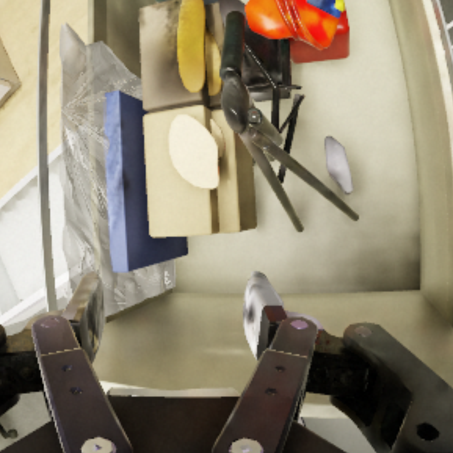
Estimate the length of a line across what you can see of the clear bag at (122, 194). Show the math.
Real size ~ 26.2 cm
Edges: (116, 58), (128, 307)
Size in pixels = sqrt((128 - 116)**2 + (307 - 58)**2) = 249 px
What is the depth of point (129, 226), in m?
0.383
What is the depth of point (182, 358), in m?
0.275
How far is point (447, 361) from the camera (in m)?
0.205
